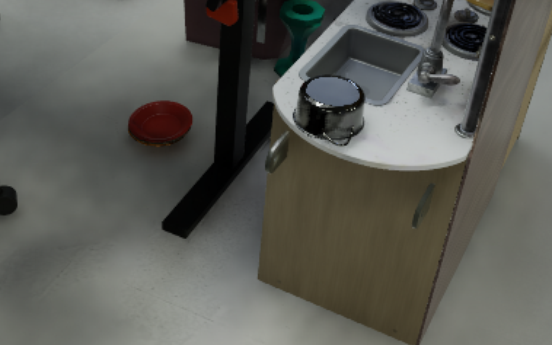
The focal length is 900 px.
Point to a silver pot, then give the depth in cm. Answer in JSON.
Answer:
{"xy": [328, 93], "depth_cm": 157.7}

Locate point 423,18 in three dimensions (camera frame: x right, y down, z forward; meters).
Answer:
(0.316, -0.332, 1.927)

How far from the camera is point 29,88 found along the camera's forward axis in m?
2.597

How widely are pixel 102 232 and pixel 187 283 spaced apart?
264 millimetres

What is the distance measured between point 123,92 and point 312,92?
45.86 inches

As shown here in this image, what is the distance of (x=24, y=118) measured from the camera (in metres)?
2.482

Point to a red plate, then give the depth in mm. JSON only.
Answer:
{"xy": [165, 117], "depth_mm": 2495}

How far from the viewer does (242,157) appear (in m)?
2.370

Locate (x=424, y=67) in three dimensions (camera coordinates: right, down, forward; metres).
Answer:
(0.279, -0.197, 1.688)

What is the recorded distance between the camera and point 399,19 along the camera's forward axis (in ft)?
6.214

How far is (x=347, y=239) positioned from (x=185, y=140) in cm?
74.6

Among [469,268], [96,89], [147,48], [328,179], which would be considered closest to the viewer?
[328,179]

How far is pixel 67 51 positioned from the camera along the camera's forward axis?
2762 millimetres

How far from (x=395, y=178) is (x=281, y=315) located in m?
0.466

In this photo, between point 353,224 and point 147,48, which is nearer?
point 353,224

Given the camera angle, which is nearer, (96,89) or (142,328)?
(142,328)

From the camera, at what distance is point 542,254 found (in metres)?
2.232

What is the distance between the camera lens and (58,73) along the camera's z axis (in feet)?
8.748

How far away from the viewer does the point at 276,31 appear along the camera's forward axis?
2.749 metres
